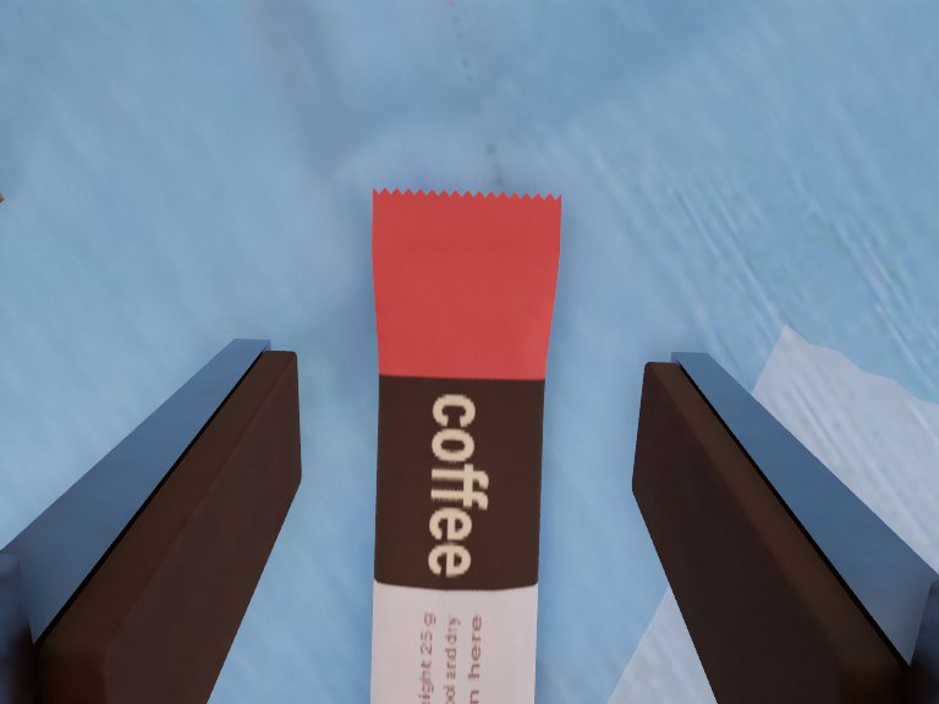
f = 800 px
distance left right from fingers to pixel x=422, y=203, in cm?
left by 0.5

How far to go forward till I'm level with pixel x=470, y=267, in cm? Just the number.
1.3

What distance along the pointing axis separates the jaws from pixel x=483, y=367, in cm? Just the number.
0.7

To point the jaws dead-on at pixel x=483, y=367, how much should they move horizontally and vertically in the gripper's own frame, in cm?
right by 0.2, up by 0.3

Along the line the hand is pointing, how far ahead of the fingertips does pixel x=422, y=203 lie, in cm? Just the number.
1.6

My camera shows pixel x=470, y=267; should I move up or down in this frame to point straight at it?
up

